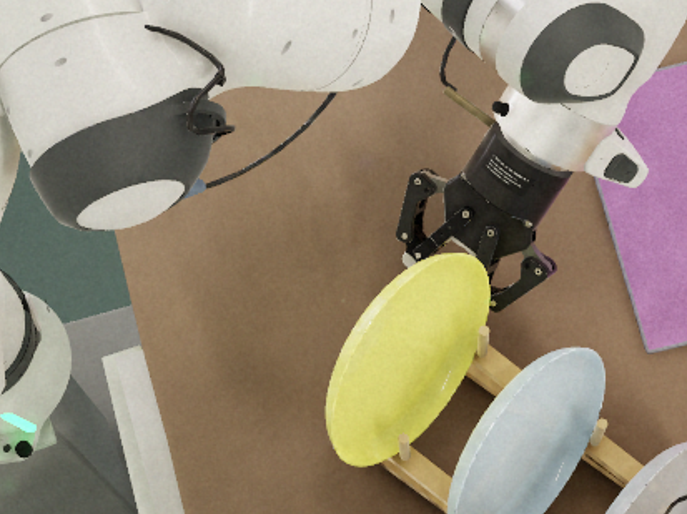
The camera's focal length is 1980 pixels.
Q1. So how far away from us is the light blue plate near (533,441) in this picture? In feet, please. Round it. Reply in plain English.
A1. Its depth is about 5 feet.

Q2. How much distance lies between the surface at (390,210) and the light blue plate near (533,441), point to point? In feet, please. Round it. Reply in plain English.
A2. About 1 foot, straight-line.

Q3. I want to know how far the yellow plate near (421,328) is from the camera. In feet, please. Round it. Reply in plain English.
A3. Roughly 5 feet.

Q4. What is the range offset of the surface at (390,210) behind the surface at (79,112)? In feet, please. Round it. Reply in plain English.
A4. Around 2 feet deeper.

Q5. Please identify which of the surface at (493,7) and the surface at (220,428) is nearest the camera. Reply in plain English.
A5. The surface at (493,7) is nearer the lens.

